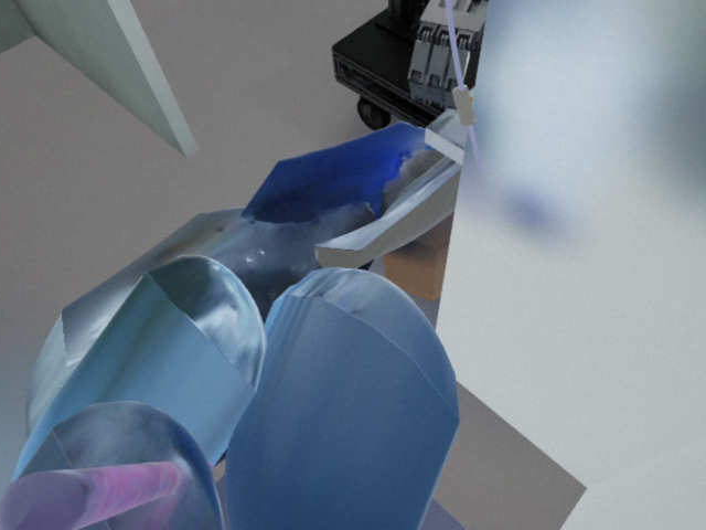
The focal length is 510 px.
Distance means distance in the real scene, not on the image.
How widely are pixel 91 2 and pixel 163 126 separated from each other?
44.9 centimetres

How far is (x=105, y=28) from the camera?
63.08 inches

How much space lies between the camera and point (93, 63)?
2013 mm

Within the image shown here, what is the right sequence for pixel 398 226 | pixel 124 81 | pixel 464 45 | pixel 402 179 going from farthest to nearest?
1. pixel 124 81
2. pixel 402 179
3. pixel 398 226
4. pixel 464 45

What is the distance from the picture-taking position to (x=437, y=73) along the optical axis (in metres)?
0.827

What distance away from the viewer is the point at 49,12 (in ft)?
6.488

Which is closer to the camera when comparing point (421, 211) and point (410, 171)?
point (421, 211)

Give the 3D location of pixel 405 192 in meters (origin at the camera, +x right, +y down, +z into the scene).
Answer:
(0.119, -0.165, 1.142)

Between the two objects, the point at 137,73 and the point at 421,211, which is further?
the point at 137,73

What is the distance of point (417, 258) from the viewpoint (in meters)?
1.322

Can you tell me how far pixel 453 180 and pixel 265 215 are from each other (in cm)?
50.6

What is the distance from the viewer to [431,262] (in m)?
1.298

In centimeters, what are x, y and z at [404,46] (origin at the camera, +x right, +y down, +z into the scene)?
(16.8, -71.2, 164.4)

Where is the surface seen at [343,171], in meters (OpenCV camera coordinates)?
(-0.024, -0.248, 1.340)

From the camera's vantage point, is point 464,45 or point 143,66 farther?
point 143,66

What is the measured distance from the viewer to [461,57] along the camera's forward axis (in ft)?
2.634

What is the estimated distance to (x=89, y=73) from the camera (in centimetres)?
216.7

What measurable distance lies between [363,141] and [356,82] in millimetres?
419

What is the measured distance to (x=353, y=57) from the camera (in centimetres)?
163.2

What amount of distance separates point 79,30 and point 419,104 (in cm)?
125.3

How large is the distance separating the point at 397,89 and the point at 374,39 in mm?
230

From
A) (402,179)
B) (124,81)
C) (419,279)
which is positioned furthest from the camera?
(124,81)

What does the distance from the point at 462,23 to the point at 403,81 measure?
0.772 metres
